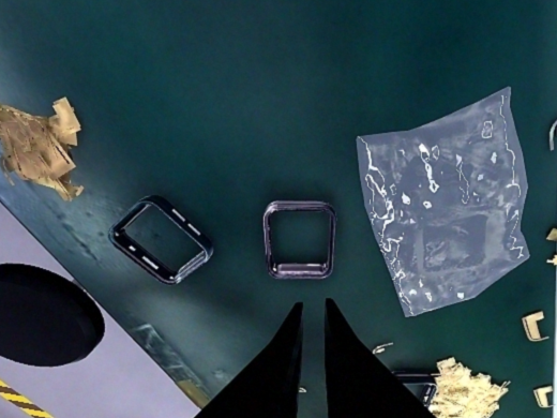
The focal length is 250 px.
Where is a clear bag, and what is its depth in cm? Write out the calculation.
Location: (470, 157)
Edge pixels: (372, 231), (526, 180)
Span in the image = √((526 - 372)² + (231 - 180)²) = 162 px
True span ≈ 9.0 cm
Distance from the camera = focal length · true span / span in the image = 250 · 9.0 / 162 = 13.9 cm
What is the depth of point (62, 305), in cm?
56.1
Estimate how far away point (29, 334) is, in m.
0.60
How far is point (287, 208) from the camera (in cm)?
14.0
